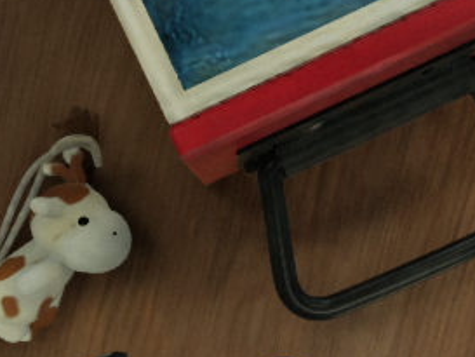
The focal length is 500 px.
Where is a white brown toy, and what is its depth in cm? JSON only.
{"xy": [16, 303], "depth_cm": 17.8}
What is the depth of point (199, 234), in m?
0.202
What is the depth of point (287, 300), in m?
0.164
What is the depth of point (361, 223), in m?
0.205
